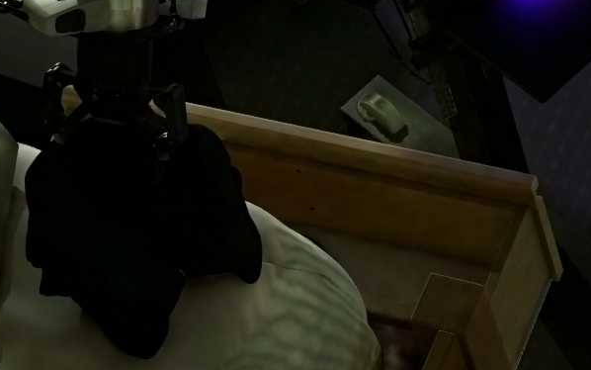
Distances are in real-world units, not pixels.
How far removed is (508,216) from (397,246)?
0.203m

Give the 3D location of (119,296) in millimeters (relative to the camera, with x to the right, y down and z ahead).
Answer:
(-173, 109, 4239)

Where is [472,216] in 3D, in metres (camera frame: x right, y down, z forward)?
(0.204, 0.036, 4.974)

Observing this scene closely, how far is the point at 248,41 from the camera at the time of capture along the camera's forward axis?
6.023 m

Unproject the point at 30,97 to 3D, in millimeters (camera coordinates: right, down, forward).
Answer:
(-339, -112, 5496)

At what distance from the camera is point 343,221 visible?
5.101 m

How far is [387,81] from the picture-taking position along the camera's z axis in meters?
5.892

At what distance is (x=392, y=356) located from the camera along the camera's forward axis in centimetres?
458.7

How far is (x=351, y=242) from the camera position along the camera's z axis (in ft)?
16.790

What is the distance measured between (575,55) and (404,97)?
903 millimetres

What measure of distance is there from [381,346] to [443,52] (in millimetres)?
617

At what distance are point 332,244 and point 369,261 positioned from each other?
53mm

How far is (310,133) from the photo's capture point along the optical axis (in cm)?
500.2

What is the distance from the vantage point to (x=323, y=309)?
442.7 centimetres

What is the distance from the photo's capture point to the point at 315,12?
602.6 cm

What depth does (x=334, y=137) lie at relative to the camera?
16.376 ft

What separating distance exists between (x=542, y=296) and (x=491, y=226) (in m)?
0.114

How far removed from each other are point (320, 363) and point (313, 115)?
153.2 centimetres
